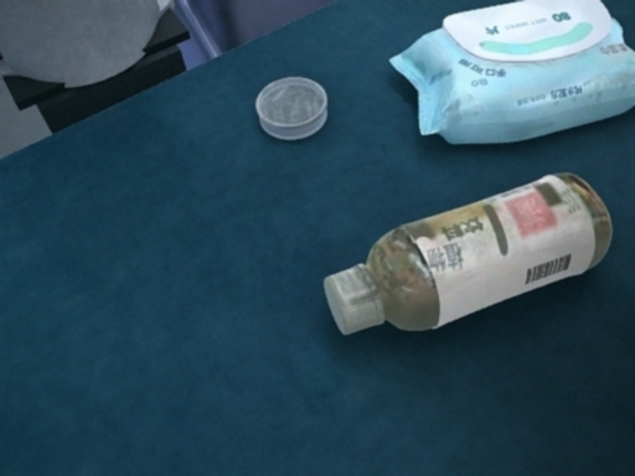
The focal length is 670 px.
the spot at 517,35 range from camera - 52.0 centimetres.
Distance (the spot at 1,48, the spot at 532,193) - 47.4 centimetres.
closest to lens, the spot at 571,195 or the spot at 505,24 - The spot at 571,195.
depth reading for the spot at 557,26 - 52.3 centimetres.
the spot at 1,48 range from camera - 60.2 centimetres.
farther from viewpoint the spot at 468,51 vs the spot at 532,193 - The spot at 468,51.
